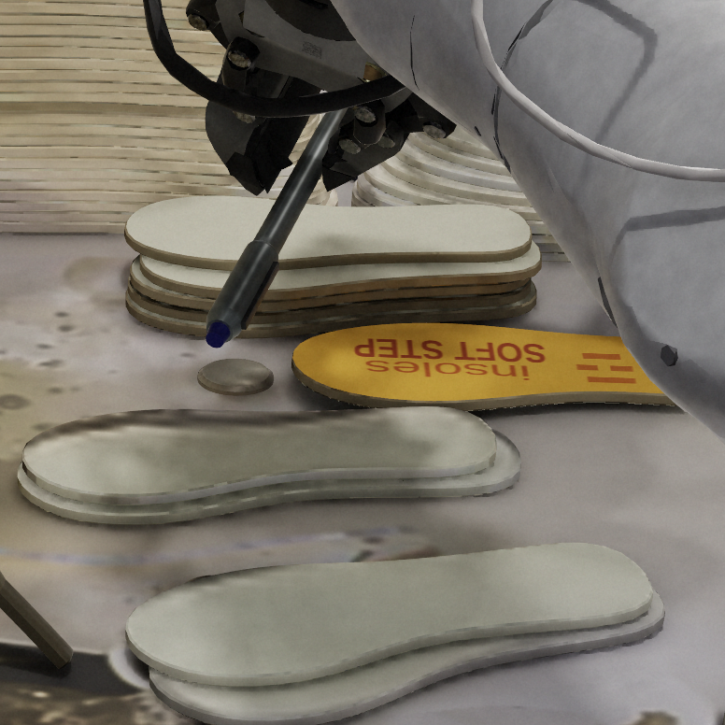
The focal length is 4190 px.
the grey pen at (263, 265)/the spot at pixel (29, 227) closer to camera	The grey pen at (263, 265).
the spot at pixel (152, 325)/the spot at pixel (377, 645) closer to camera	The spot at pixel (377, 645).
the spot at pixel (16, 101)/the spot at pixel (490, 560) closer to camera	The spot at pixel (490, 560).
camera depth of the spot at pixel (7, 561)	4.6 ft.
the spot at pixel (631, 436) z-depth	4.9 ft.
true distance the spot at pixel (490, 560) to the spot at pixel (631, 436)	0.4 ft.
